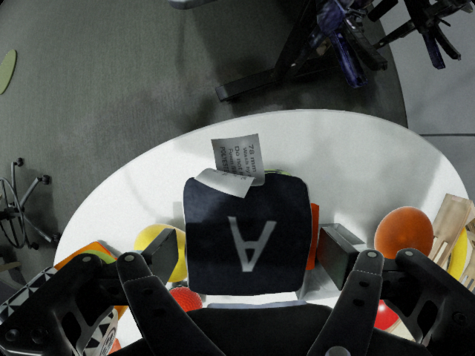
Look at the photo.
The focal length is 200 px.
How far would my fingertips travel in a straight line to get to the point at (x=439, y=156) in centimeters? 29 cm
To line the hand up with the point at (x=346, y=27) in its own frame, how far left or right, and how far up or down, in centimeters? right by 12 cm and up by 20 cm
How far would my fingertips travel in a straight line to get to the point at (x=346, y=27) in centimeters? 24 cm
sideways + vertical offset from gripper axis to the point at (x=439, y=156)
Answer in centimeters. right by 28 cm and up by 6 cm
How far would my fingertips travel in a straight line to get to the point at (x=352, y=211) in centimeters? 13 cm
